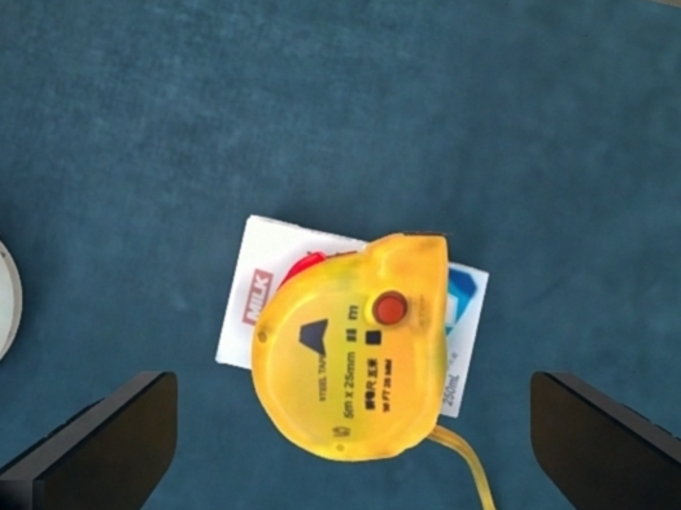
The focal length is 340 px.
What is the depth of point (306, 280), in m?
0.113
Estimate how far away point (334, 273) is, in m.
0.112
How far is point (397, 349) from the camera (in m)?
0.109
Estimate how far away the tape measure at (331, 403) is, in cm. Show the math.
True size ≈ 5.8 cm
Endpoints: (268, 414), (444, 384)
Size in pixels = √((444 − 268)² + (414 − 384)²) = 179 px
Depth = focal length × true size ÷ size in pixels = 340 × 5.8 ÷ 179 = 11.0 cm
